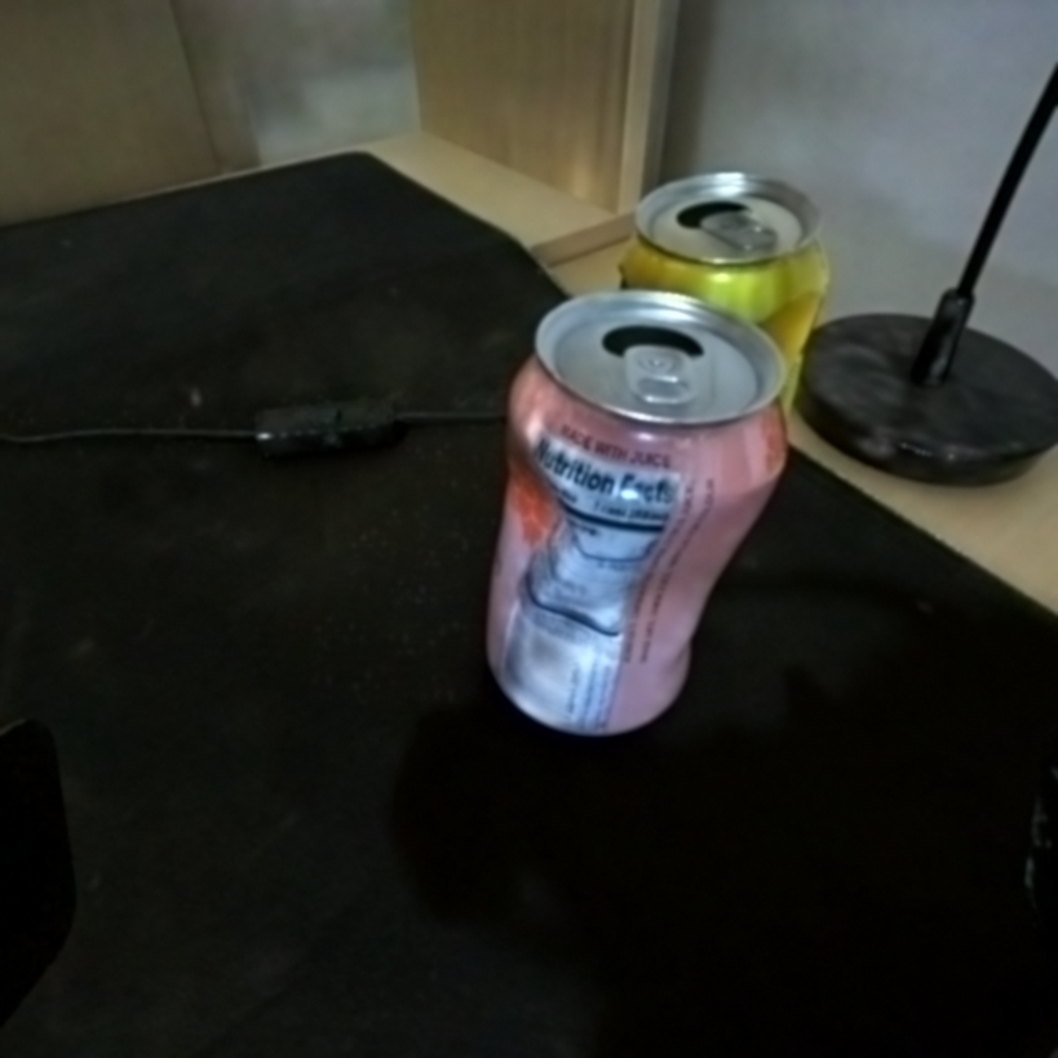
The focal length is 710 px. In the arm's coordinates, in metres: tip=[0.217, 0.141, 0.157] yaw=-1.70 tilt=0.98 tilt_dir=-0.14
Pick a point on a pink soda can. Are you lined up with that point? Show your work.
Pink soda can: at (590, 582)
Spot straight below the gripper: (533, 1018)
Offset right in the picture ≈ 0.011 m
Offset up in the picture ≈ 0.067 m
Picture right, in the arm's axes = (cos(yaw), sin(yaw)) = (cos(-1.70), sin(-1.70)) = (-0.129, -0.992)
Picture up, in the arm's axes = (-sin(yaw), cos(yaw)) = (0.992, -0.129)
Move = offset right × picture right + offset up × picture up = 0.011 × (-0.129, -0.992) + 0.067 × (0.992, -0.129) = (0.065, -0.020) m
Goal = tip + move = (0.217, 0.141) + (0.065, -0.020) = (0.282, 0.121) m
Length of the move = √(0.065² + (-0.020)²) = 0.068 m
Lined up (within 0.02 m)? 0.068 ≥ 0.02, so no
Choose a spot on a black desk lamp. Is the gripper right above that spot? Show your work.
Black desk lamp: at (973, 409)
Spot straight below the gripper: (533, 1018)
Offset right in the picture ≈ 0.196 m
Offset up in the picture ≈ 0.223 m
Picture right, in the arm's axes = (cos(yaw), sin(yaw)) = (cos(-1.70), sin(-1.70)) = (-0.129, -0.992)
Picture up, in the arm's axes = (-sin(yaw), cos(yaw)) = (0.992, -0.129)
Move = offset right × picture right + offset up × picture up = 0.196 × (-0.129, -0.992) + 0.223 × (0.992, -0.129) = (0.196, -0.223) m
Goal = tip + move = (0.217, 0.141) + (0.196, -0.223) = (0.413, -0.082) m
Length of the move = √(0.196² + (-0.223)²) = 0.297 m
Lined up (within 0.02 m)? 0.297 ≥ 0.02, so no
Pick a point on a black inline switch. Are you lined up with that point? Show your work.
Black inline switch: at (299, 423)
Spot straight below the gripper: (533, 1018)
Offset right in the picture ≈ -0.099 m
Offset up in the picture ≈ 0.211 m
Picture right, in the arm's axes = (cos(yaw), sin(yaw)) = (cos(-1.70), sin(-1.70)) = (-0.129, -0.992)
Picture up, in the arm's axes = (-sin(yaw), cos(yaw)) = (0.992, -0.129)
Move = offset right × picture right + offset up × picture up = -0.099 × (-0.129, -0.992) + 0.211 × (0.992, -0.129) = (0.222, 0.071) m
Goal = tip + move = (0.217, 0.141) + (0.222, 0.071) = (0.439, 0.212) m
Length of the move = √(0.222² + 0.071²) = 0.233 m
Lined up (within 0.02 m)? 0.233 ≥ 0.02, so no
